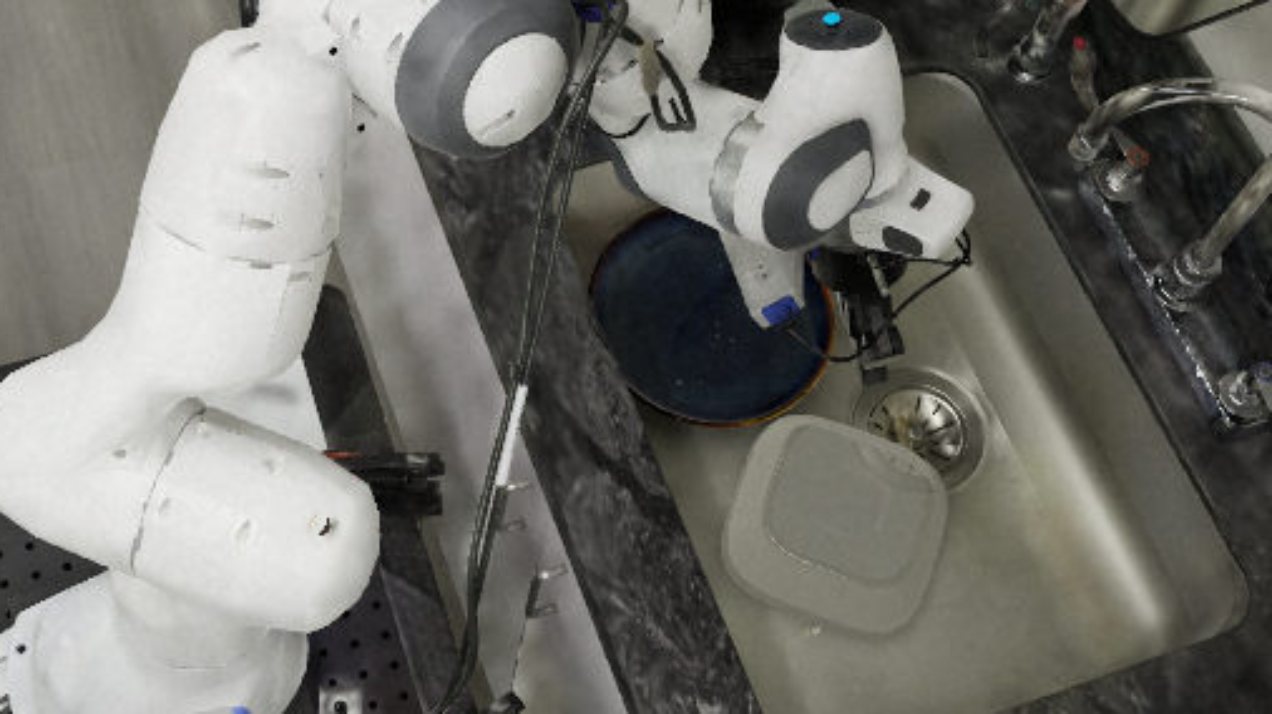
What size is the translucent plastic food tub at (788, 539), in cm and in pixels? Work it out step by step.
Real size ~ 17.5 cm
Edges: (734, 492), (937, 560)
Size in pixels = sqrt((937 - 734)**2 + (560 - 492)**2) = 214 px
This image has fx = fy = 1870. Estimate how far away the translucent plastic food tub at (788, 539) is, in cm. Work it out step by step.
Distance = focal length * real size / size in pixels = 1870 * 17.5 / 214 = 152.9 cm
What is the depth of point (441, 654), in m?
1.49
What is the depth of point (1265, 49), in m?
1.45
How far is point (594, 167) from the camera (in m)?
1.60
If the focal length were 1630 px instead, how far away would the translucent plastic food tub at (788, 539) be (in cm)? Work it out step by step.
Distance = focal length * real size / size in pixels = 1630 * 17.5 / 214 = 133.3 cm
